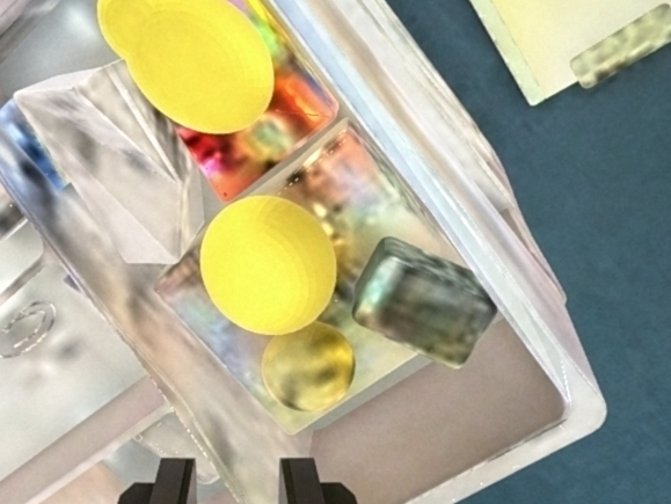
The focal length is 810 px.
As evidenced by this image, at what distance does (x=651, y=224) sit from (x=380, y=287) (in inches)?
10.45

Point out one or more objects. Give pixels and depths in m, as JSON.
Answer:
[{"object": "small rectangular block", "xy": [401, 278], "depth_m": 0.189}, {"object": "yellow ball", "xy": [270, 240], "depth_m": 0.179}, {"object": "yellow toy", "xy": [209, 87], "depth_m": 0.165}]

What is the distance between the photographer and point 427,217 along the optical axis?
216 mm

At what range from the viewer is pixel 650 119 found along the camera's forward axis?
1.297 ft

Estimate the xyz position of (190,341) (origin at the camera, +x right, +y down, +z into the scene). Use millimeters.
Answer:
(-40, 25, 220)

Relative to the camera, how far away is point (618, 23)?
1.234 ft

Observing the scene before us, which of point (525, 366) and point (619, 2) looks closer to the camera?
point (525, 366)

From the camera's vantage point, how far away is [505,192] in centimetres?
26.4

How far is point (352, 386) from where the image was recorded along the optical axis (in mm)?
219

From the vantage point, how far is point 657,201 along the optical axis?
0.409 meters

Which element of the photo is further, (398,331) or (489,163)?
(489,163)

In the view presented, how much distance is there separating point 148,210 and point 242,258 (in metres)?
0.032

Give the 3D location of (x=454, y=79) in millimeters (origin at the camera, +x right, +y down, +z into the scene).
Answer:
(54, -80, 391)

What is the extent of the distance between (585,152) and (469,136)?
0.360ft

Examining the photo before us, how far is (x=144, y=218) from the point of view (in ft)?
0.634

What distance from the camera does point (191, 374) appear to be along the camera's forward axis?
21.0 centimetres

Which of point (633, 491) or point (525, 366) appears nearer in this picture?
point (525, 366)

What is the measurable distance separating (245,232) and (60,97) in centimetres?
5.1
